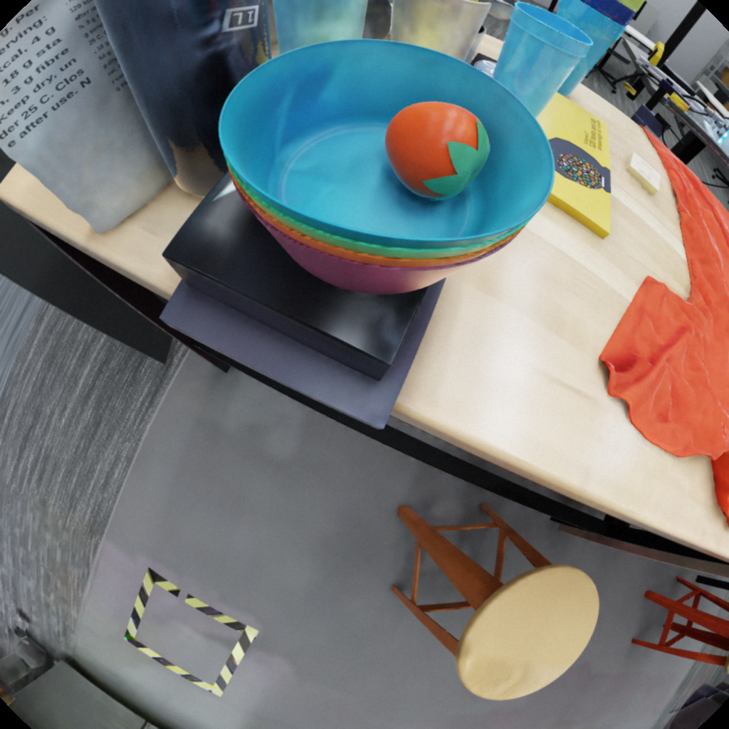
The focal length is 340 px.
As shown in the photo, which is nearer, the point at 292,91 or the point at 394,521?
the point at 292,91

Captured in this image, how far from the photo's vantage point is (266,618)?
39.55 inches

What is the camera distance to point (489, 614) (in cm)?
46.2

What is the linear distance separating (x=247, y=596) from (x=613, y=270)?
140.1 centimetres

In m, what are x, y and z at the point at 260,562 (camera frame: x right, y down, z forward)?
(-0.380, 0.720, 1.058)

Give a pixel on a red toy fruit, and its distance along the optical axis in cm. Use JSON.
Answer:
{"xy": [438, 149], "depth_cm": 10.5}

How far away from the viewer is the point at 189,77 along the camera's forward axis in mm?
113

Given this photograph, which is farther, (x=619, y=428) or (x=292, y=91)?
(x=619, y=428)

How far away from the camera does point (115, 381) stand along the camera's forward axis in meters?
1.150

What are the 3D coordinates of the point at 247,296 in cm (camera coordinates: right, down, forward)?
(-5.3, -3.1, 14.5)

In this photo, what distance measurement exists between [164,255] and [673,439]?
39.7cm

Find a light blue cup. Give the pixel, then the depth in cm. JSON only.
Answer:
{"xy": [530, 53], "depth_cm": 17.0}

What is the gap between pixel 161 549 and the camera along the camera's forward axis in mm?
1024

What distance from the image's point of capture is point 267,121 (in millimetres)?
118

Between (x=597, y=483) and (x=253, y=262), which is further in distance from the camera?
(x=597, y=483)

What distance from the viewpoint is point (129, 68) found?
9.7 centimetres

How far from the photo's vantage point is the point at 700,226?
285 mm

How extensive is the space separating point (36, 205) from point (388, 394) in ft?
1.281

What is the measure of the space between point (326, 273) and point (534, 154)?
3.90 inches
